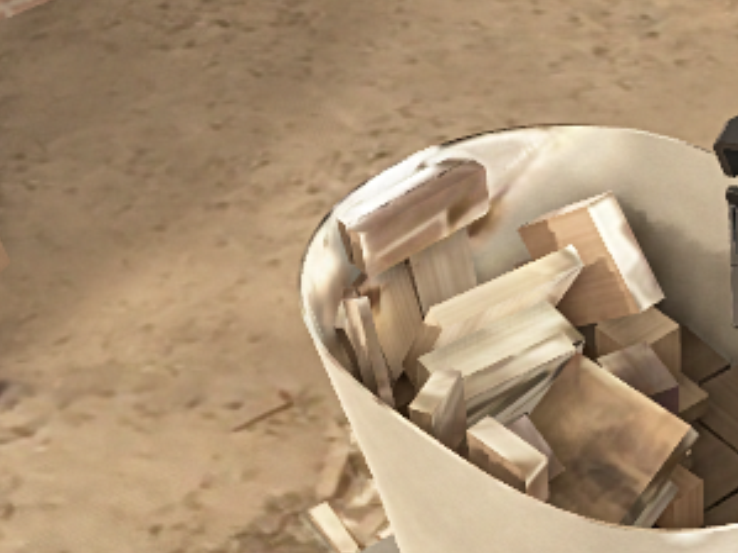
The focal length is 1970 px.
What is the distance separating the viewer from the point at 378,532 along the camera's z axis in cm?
275.6

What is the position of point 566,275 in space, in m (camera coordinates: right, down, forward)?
(0.136, -0.001, 1.350)

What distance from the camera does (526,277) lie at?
1339 mm

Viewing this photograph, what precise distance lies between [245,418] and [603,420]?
5.716 feet

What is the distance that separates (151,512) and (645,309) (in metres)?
1.571

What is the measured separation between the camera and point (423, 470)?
3.973ft

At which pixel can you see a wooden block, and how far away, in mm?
(472, 317), 1326 mm

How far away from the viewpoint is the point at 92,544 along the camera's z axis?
9.233 ft

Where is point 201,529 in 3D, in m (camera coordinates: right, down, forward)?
(-0.239, 0.361, 2.815)

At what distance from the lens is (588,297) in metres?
1.400

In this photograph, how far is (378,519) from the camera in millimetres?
2776

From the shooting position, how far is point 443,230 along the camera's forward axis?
4.597ft

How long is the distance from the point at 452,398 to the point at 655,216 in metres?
0.284

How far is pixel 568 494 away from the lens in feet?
4.129
